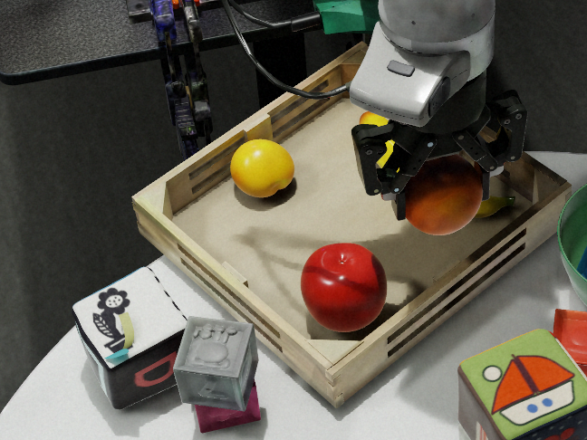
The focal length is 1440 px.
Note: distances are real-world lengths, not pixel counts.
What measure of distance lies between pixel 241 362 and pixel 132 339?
10.9cm

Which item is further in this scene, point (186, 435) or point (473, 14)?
point (186, 435)

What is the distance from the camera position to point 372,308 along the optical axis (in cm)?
125.9

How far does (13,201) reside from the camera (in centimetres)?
243.4

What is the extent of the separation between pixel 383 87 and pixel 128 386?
36.4cm

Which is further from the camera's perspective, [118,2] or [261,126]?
[118,2]

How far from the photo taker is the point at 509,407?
1.055m

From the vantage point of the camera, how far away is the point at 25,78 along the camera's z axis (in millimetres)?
1491

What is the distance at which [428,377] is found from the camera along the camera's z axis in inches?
49.82

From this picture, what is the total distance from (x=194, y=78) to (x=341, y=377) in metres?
0.435

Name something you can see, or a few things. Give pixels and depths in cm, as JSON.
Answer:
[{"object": "yellow orange toy peach", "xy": [247, 167], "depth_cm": 137.6}, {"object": "red toy fruit", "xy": [346, 274], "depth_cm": 124.6}, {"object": "black-and-white letter block", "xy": [139, 349], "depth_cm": 121.0}, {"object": "grey block", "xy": [229, 355], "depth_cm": 116.8}, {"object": "colourful picture block", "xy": [500, 387], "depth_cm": 106.7}]

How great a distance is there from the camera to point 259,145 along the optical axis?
1.383m

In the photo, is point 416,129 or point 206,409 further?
point 206,409

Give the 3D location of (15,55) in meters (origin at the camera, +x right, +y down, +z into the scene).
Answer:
(-0.292, -0.173, 1.502)

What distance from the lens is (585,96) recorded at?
2.497 m

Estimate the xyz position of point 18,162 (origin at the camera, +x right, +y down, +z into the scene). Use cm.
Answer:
(-47.9, -10.0, 249.3)

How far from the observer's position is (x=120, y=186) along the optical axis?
243.8 cm

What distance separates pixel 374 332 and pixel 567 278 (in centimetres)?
20.7
